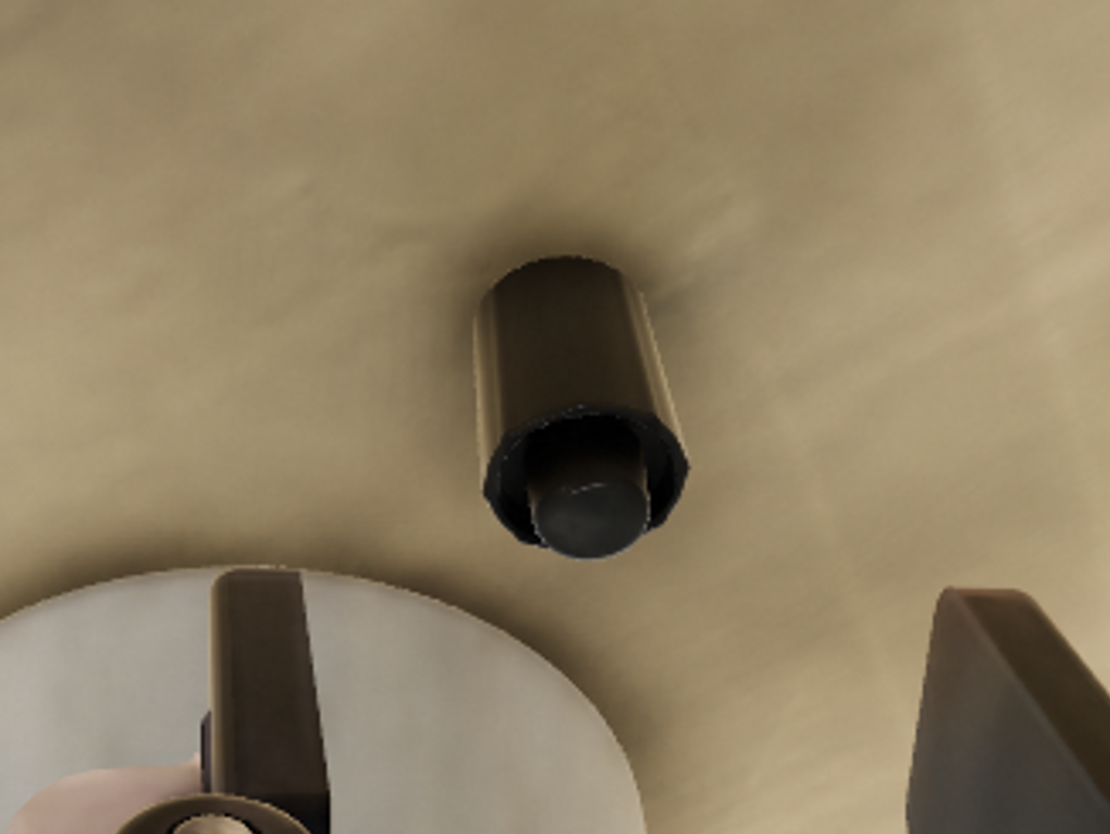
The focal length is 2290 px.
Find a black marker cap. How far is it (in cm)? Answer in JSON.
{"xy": [560, 365], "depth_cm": 19.9}
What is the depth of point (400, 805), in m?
0.21
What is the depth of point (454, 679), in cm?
22.7
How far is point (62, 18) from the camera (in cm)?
19.5
